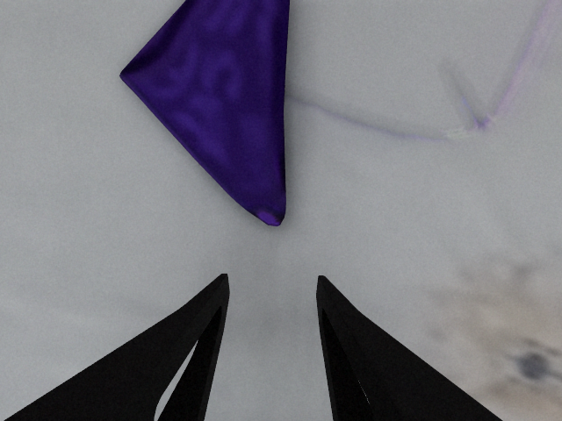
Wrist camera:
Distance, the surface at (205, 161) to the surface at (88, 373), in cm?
Roughly 13.1 centimeters
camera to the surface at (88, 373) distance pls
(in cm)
Roughly 4.6 centimeters
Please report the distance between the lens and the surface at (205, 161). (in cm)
Roughly 15.6 centimeters
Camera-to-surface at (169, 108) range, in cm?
Roughly 15.6 centimeters
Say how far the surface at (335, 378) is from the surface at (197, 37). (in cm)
Roughly 21.0 centimeters
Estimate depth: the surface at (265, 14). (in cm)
Roughly 14.0 centimeters
